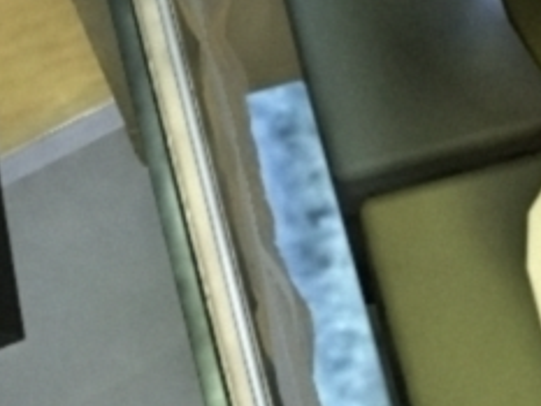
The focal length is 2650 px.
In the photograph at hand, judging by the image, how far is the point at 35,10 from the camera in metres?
0.942

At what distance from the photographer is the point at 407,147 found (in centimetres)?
64.1

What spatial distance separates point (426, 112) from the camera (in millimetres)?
643

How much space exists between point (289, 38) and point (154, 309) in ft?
1.589

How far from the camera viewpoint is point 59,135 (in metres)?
0.935

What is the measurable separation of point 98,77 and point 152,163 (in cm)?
20.2

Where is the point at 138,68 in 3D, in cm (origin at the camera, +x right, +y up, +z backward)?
(-3.7, 3.8, -74.4)

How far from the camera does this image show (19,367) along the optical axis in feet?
4.051

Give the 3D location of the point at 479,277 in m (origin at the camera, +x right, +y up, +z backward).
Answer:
(0.050, -0.018, -0.630)

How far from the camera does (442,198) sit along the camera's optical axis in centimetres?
63.6

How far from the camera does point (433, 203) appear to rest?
63.6cm

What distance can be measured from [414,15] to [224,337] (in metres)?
0.110

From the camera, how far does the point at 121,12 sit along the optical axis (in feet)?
2.457

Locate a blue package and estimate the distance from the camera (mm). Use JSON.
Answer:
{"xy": [296, 184], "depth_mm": 602}
